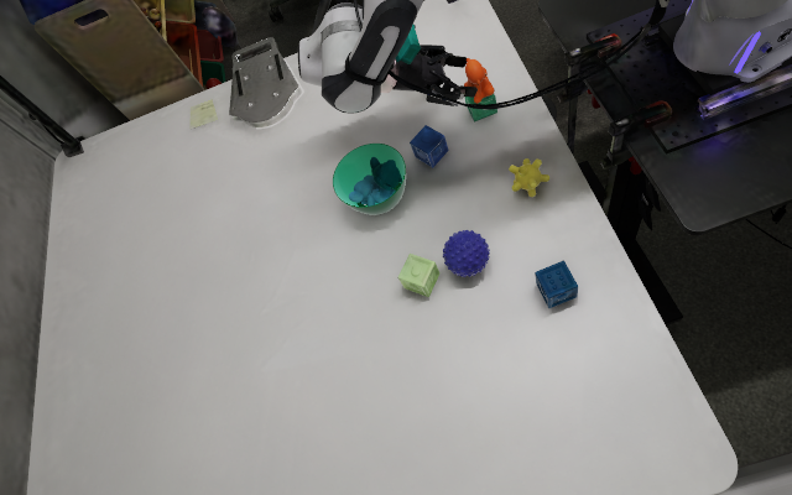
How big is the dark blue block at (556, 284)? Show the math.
Actual size ≈ 6.6 cm
Edges: (539, 291), (574, 277)
Size in pixels = √((574 − 539)² + (291 − 277)²) = 38 px
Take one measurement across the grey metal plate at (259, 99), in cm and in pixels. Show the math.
Actual size ≈ 17.0 cm
Edges: (230, 100), (289, 69)
Size in pixels = √((289 − 230)² + (100 − 69)²) = 67 px
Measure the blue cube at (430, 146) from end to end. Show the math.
Actual size ≈ 7.1 cm
Edges: (417, 134), (441, 157)
Size in pixels = √((441 − 417)² + (157 − 134)²) = 33 px
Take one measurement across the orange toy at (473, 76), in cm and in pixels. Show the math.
Actual size ≈ 8.2 cm
Edges: (466, 63), (486, 96)
Size in pixels = √((486 − 466)² + (96 − 63)²) = 39 px
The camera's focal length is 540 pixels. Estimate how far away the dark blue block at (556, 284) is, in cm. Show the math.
Distance from the camera = focal length × actual size / size in pixels = 540 × 6.6 / 38 = 93.8 cm
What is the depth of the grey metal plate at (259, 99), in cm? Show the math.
Distance from the camera = focal length × actual size / size in pixels = 540 × 17.0 / 67 = 137.0 cm
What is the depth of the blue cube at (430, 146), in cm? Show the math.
Distance from the camera = focal length × actual size / size in pixels = 540 × 7.1 / 33 = 116.2 cm
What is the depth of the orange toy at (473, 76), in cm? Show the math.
Distance from the camera = focal length × actual size / size in pixels = 540 × 8.2 / 39 = 113.5 cm
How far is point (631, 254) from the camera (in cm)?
148.4
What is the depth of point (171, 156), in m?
1.35
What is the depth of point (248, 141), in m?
1.31
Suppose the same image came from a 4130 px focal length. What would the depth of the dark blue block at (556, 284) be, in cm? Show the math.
Distance from the camera = focal length × actual size / size in pixels = 4130 × 6.6 / 38 = 717.3 cm
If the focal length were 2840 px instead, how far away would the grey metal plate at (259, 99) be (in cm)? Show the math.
Distance from the camera = focal length × actual size / size in pixels = 2840 × 17.0 / 67 = 720.6 cm
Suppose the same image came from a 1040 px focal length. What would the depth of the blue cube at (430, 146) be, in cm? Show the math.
Distance from the camera = focal length × actual size / size in pixels = 1040 × 7.1 / 33 = 223.8 cm
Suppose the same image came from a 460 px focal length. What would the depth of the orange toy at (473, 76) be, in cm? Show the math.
Distance from the camera = focal length × actual size / size in pixels = 460 × 8.2 / 39 = 96.7 cm
